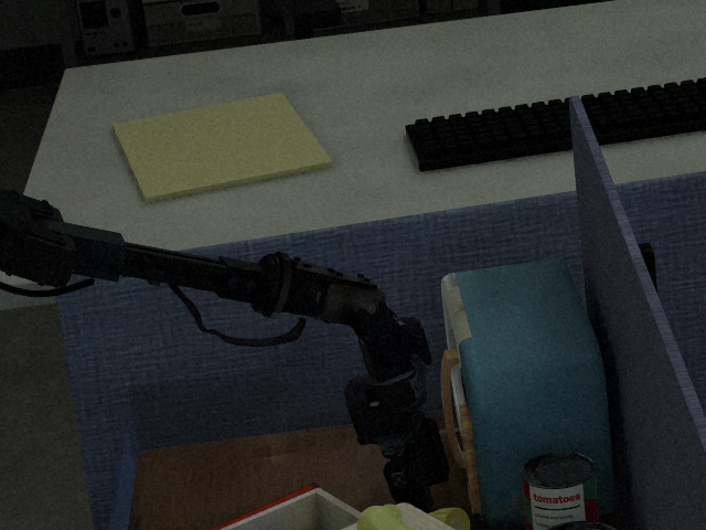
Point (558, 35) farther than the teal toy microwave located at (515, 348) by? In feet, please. 3.5 feet
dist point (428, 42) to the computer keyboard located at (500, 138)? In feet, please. 1.5 feet
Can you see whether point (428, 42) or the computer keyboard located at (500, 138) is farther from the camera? point (428, 42)
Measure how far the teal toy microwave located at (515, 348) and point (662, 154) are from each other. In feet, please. 2.2 feet
